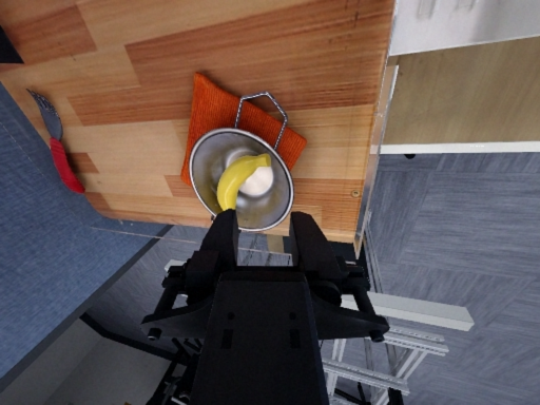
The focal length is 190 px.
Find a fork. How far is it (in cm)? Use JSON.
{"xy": [50, 112], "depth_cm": 22.4}
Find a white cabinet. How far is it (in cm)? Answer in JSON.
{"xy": [517, 146], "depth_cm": 22.2}
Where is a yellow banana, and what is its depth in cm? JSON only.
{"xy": [237, 175], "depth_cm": 17.0}
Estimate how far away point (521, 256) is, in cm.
77.9
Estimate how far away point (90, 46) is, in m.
0.171
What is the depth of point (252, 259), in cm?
126.5
